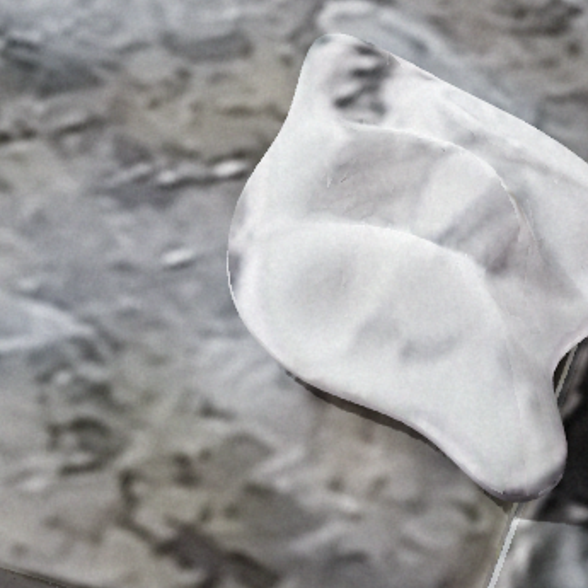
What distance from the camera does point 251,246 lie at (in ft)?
2.054

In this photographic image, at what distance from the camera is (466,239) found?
24.24 inches

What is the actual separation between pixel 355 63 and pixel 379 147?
0.022 meters

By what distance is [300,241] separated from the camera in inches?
24.43

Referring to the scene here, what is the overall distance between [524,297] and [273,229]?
0.039 metres

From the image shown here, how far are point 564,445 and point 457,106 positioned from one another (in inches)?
2.17

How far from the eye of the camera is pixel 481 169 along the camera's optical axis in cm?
61.5

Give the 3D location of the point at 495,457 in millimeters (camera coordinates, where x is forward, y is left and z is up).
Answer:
(606, -28, -23)

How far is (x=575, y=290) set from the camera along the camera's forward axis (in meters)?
0.622

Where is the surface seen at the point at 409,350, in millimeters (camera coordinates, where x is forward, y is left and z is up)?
(614, -17, -8)

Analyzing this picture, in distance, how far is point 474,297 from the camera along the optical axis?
60.9 centimetres

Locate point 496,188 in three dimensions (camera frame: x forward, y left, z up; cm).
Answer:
(61.3, -2.9, 1.5)

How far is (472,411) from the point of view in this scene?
23.95 inches

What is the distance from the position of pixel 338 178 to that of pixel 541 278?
1.32 inches

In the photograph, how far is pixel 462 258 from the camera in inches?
24.18

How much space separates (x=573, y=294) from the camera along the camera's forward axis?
622 millimetres

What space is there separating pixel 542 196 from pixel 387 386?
0.037m
